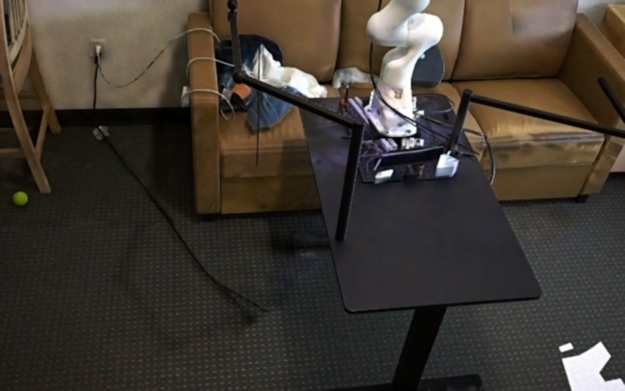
Which one's nearer, pixel column 52, row 117 or the wooden chair located at column 10, row 80?
a) pixel column 52, row 117
b) the wooden chair located at column 10, row 80
b
If I drew a straight line from the wooden chair located at column 10, row 80 to the small white box located at column 443, row 167, how long would it be?
a) 2.7 ft
b) 5.7 ft
c) 3.9 ft
b
Which has the larger distance to the camera, pixel column 368, row 223 or pixel column 195, row 39?
a) pixel column 368, row 223
b) pixel column 195, row 39
b
